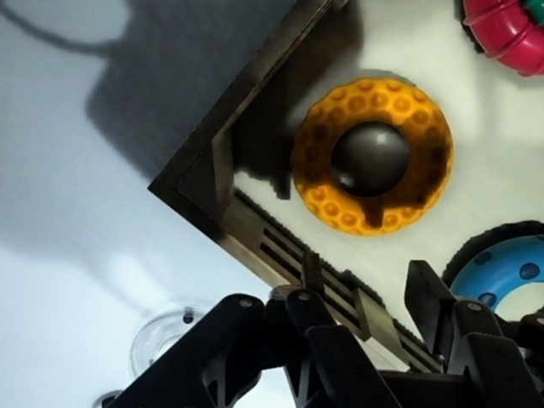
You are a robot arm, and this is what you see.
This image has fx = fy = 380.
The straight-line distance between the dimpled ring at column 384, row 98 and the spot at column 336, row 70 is 3.4 cm.
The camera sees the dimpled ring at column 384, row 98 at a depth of 19.2 cm.
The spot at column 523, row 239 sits 21.8 cm from the camera.
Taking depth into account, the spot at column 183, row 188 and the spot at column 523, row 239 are 19.3 cm apart.
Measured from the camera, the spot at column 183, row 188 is 18.3 cm away.
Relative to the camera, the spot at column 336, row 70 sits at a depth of 21.0 cm.
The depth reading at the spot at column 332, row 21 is 20.2 cm.
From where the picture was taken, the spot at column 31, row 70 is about 22.3 cm away.
